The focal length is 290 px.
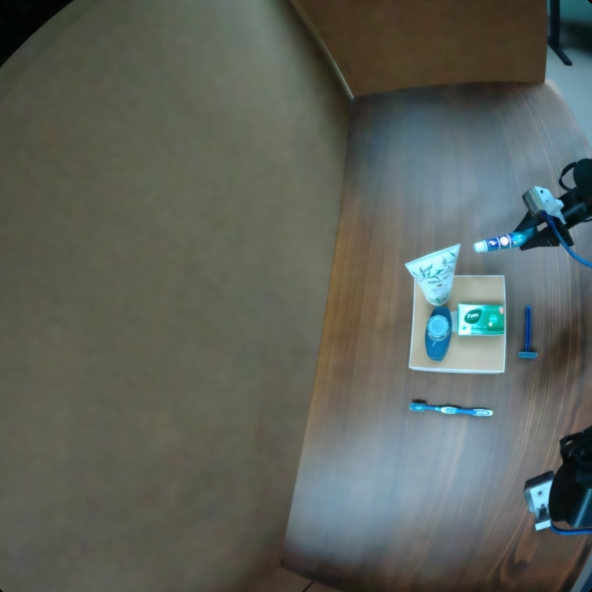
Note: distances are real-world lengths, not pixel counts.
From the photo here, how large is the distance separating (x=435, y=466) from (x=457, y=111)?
98.3 cm

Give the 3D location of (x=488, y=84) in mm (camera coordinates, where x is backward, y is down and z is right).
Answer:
(-625, -713, 648)

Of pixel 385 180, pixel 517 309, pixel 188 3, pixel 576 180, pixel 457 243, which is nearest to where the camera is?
pixel 576 180

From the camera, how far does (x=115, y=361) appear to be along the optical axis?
0.269 meters

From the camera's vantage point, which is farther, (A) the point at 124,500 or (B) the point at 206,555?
(B) the point at 206,555

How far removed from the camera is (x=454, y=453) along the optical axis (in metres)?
0.483

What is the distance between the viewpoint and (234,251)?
1.421ft

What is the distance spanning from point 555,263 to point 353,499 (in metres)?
0.726

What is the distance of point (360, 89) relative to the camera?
84.2 centimetres

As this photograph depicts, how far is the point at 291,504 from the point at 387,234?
2.478ft

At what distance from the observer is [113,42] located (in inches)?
7.85

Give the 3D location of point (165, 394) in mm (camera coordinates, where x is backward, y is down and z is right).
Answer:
(-327, 127, -168)

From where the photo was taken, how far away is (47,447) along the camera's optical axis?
18.5 cm

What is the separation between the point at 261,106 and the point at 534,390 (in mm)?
795

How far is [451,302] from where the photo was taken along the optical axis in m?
0.485

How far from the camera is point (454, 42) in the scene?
0.535 meters

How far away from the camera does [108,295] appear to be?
262mm

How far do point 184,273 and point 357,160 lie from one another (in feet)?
2.234

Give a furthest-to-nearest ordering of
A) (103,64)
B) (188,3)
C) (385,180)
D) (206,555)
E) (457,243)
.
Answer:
1. (385,180)
2. (457,243)
3. (206,555)
4. (188,3)
5. (103,64)

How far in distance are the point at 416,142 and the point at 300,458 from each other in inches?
36.83

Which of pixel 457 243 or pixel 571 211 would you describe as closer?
pixel 571 211

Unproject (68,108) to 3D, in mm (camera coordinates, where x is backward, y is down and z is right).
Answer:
(-185, -195, -236)

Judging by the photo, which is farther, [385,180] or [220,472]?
[385,180]
